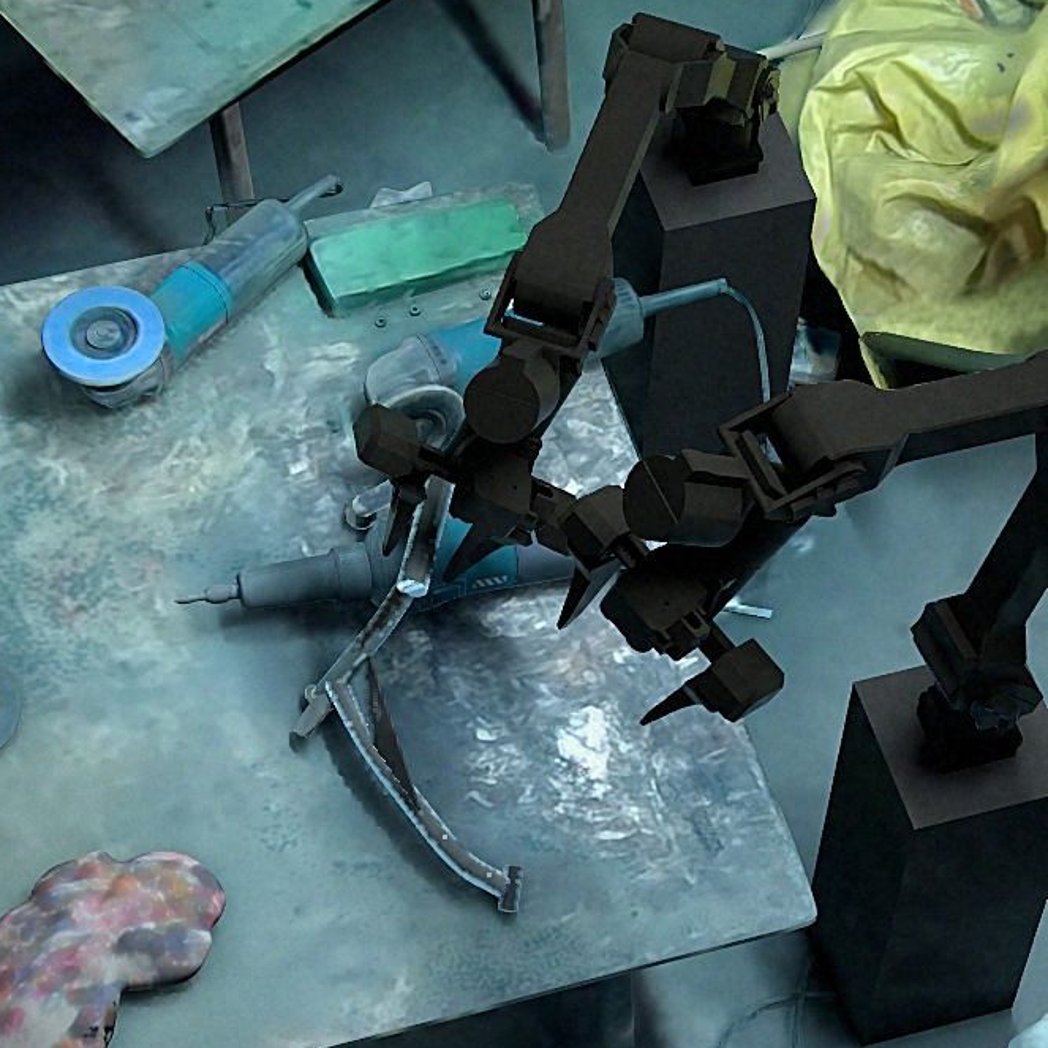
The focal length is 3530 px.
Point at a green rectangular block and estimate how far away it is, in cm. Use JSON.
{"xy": [414, 260], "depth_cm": 299.9}
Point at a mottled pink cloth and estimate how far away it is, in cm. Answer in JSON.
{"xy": [35, 966], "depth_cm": 261.2}
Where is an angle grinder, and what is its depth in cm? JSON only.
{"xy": [261, 244], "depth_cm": 296.5}
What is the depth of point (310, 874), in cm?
270.2
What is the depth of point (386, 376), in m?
2.899
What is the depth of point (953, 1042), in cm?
305.6
